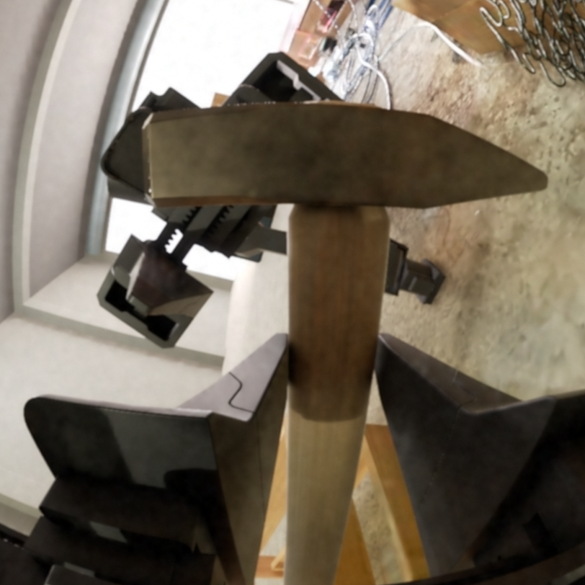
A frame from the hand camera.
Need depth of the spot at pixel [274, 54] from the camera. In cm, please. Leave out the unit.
15.2

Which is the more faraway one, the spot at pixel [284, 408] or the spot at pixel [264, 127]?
spot at pixel [284, 408]

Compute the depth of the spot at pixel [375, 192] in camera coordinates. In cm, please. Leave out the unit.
7.4

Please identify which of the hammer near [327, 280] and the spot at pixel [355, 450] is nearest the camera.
hammer near [327, 280]

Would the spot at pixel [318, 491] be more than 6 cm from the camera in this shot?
yep

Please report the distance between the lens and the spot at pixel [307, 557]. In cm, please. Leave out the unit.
13.3

